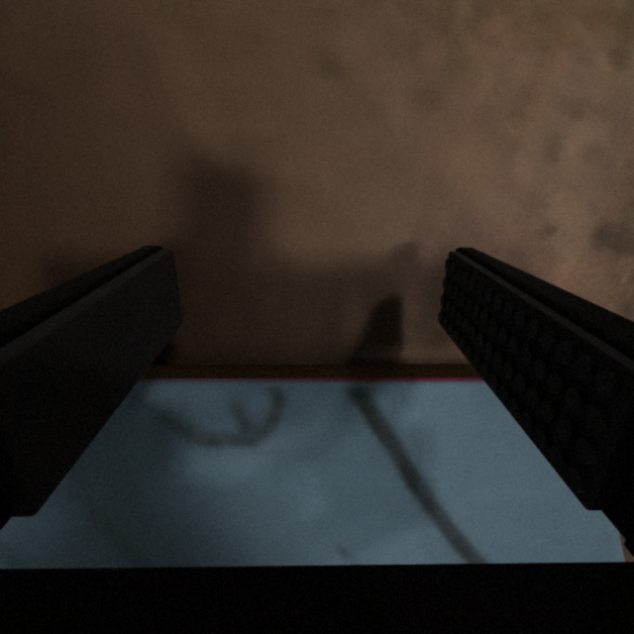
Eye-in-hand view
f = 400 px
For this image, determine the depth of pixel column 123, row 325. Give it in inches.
approximately 2.8 inches
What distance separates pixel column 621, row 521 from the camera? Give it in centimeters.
approximately 4.8 centimeters
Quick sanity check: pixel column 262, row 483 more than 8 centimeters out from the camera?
yes
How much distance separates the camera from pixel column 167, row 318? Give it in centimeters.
approximately 9.5 centimeters
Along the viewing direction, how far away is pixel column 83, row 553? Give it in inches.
approximately 5.0 inches
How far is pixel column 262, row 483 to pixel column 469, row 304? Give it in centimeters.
approximately 8.5 centimeters
